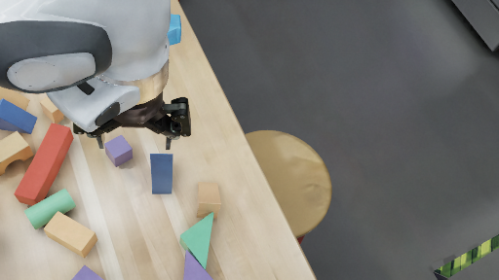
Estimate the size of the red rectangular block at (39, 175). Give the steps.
True size ~ 15.4 cm
Opposite edges: (25, 204), (66, 126)
Size in the image = sqrt((66 - 25)**2 + (204 - 126)**2) = 88 px
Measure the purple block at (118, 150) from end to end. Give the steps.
True size ~ 5.1 cm
Opposite edges: (112, 139), (125, 162)
Size in the image = sqrt((125 - 112)**2 + (162 - 139)**2) = 26 px
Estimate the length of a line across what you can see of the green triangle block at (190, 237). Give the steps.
True size ~ 5.0 cm
Opposite edges: (180, 236), (209, 241)
Size in the image = sqrt((209 - 180)**2 + (241 - 236)**2) = 29 px
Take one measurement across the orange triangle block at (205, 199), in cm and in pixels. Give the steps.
True size ~ 4.0 cm
Opposite edges: (196, 199), (220, 200)
Size in the image = sqrt((220 - 196)**2 + (200 - 199)**2) = 24 px
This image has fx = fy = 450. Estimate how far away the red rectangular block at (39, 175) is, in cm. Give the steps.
Distance from the camera = focal length * true size / size in the image = 450 * 15.4 / 88 = 78.8 cm
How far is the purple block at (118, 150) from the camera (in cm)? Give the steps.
Distance from the camera = focal length * true size / size in the image = 450 * 5.1 / 26 = 88.3 cm
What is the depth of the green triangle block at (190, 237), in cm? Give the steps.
Distance from the camera = focal length * true size / size in the image = 450 * 5.0 / 29 = 77.6 cm
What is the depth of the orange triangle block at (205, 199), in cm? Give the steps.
Distance from the camera = focal length * true size / size in the image = 450 * 4.0 / 24 = 75.0 cm
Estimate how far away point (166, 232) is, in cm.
80.7
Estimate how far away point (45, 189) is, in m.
0.793
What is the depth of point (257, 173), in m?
0.899
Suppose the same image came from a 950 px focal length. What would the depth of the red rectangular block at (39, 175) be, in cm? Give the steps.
Distance from the camera = focal length * true size / size in the image = 950 * 15.4 / 88 = 166.2 cm
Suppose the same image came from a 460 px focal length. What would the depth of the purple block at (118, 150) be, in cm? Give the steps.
Distance from the camera = focal length * true size / size in the image = 460 * 5.1 / 26 = 90.2 cm
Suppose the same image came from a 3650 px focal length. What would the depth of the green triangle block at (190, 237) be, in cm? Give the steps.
Distance from the camera = focal length * true size / size in the image = 3650 * 5.0 / 29 = 629.3 cm
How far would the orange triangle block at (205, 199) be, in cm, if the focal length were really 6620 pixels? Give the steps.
Distance from the camera = focal length * true size / size in the image = 6620 * 4.0 / 24 = 1103.3 cm
